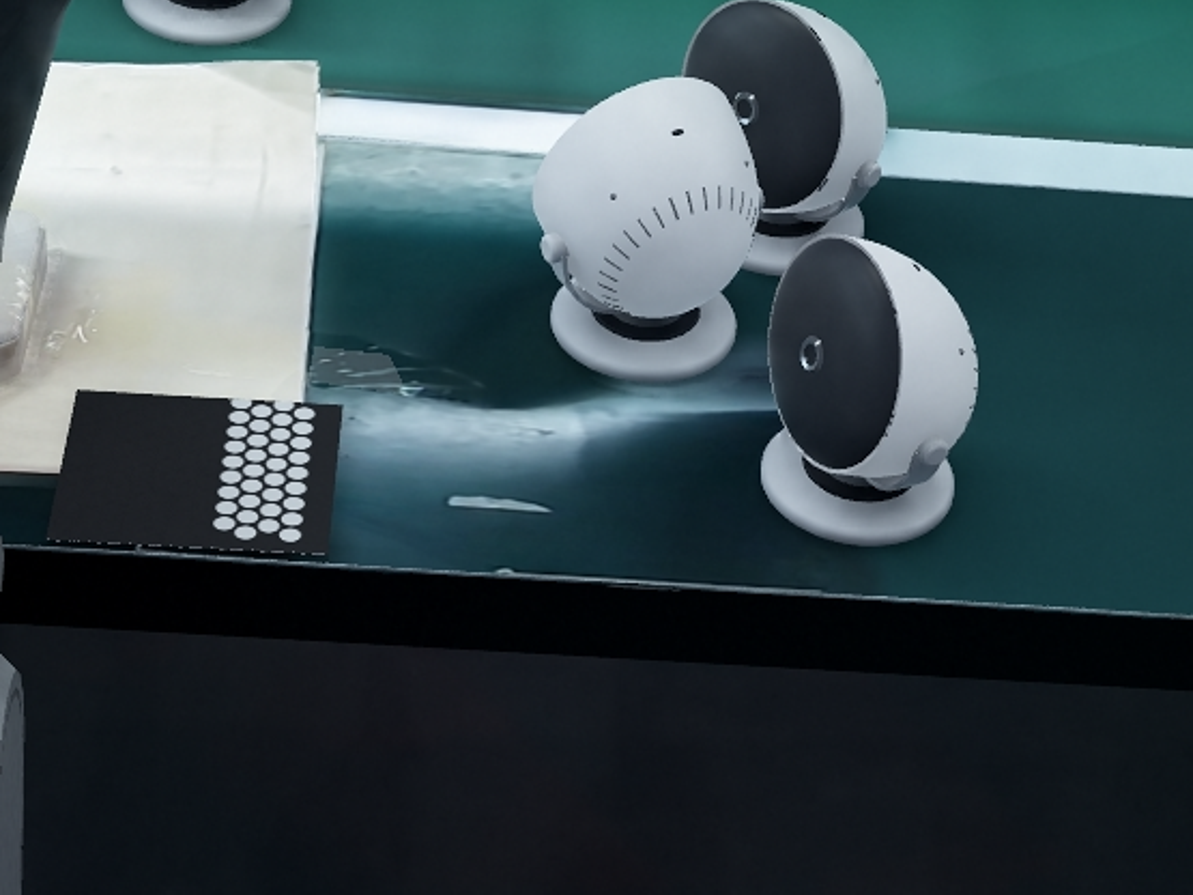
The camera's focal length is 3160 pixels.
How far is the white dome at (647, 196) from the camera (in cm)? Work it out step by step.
Physical span: about 15.4 cm
Opposite edges: (631, 88), (675, 380)
Span in pixels = sqrt((675 - 631)^2 + (380 - 88)^2) = 295 px
Depth = focal length * physical span / span in pixels = 3160 * 15.4 / 295 = 165.0 cm
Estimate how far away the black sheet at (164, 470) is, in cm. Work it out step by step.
Physical span: about 12.9 cm
Opposite edges: (62, 464), (334, 480)
Span in pixels = sqrt((334 - 62)^2 + (480 - 464)^2) = 272 px
Depth = focal length * physical span / span in pixels = 3160 * 12.9 / 272 = 149.9 cm
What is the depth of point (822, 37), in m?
1.634
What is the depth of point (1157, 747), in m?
2.554
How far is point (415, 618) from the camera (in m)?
1.507
